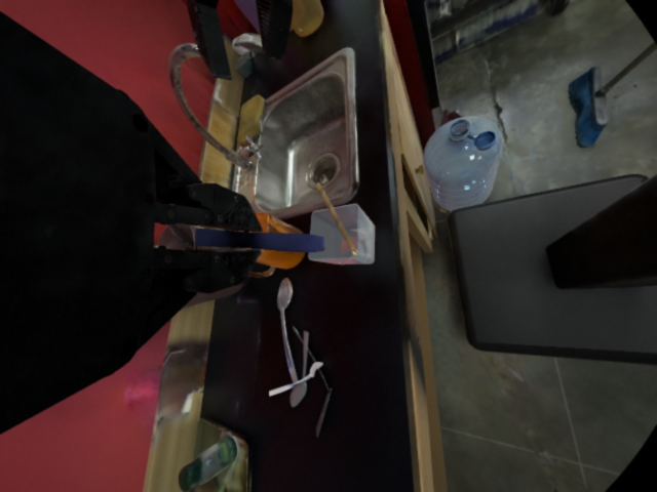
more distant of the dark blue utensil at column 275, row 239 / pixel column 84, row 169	dark blue utensil at column 275, row 239
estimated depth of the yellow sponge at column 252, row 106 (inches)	23.0
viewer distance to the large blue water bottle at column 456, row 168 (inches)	30.7
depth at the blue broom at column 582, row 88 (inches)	35.5
